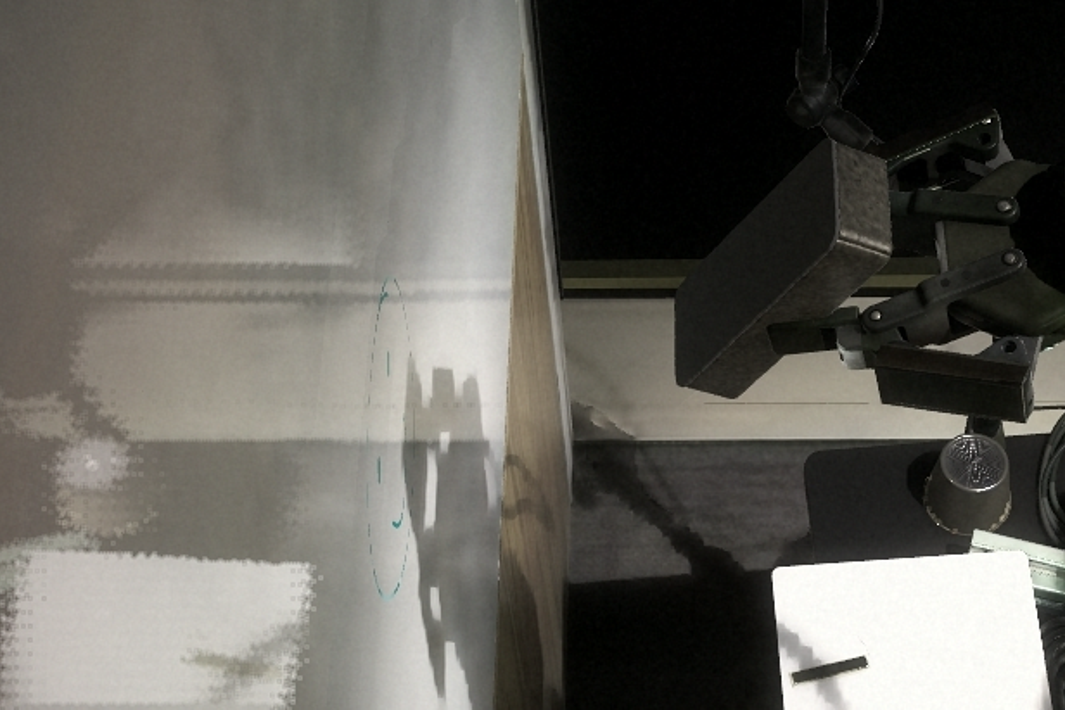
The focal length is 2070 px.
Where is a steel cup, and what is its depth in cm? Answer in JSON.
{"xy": [965, 470], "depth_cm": 167.0}
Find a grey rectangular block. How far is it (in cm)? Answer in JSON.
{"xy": [822, 230], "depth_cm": 79.7}
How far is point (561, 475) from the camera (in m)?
2.382
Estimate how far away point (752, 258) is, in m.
0.847
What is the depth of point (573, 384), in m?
2.667
